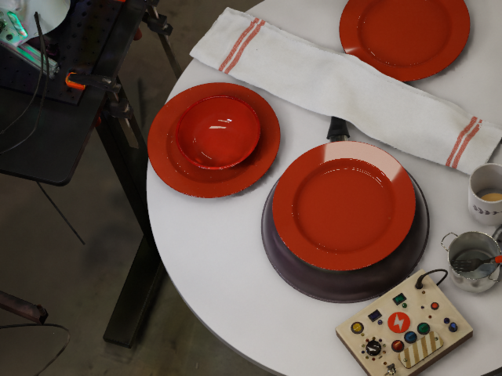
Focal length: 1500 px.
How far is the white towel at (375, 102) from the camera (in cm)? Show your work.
Real size ≈ 62.9 cm
Edges: (209, 29), (491, 153)
Size in pixels = √((491 − 209)² + (153 − 29)²) = 308 px
Distance from the camera = focal length × real size / size in pixels = 1500 × 62.9 / 308 = 306.3 cm
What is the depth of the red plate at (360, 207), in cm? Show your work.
Real size ≈ 25.8 cm
Edges: (272, 206), (415, 206)
Size in pixels = 415 − 272 = 143 px
Distance from the camera = focal length × real size / size in pixels = 1500 × 25.8 / 143 = 270.6 cm
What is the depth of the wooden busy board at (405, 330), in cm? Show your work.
Real size ≈ 19.9 cm
Edges: (358, 363), (450, 300)
Size in pixels = √((450 − 358)² + (363 − 300)²) = 112 px
Distance from the camera = focal length × real size / size in pixels = 1500 × 19.9 / 112 = 266.5 cm
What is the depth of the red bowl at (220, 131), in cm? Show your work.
Real size ≈ 16.3 cm
Edges: (179, 151), (256, 113)
Size in pixels = √((256 − 179)² + (151 − 113)²) = 86 px
Distance from the camera = focal length × real size / size in pixels = 1500 × 16.3 / 86 = 284.3 cm
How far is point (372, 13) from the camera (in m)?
2.998
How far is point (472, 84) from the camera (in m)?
2.901
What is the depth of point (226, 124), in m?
2.910
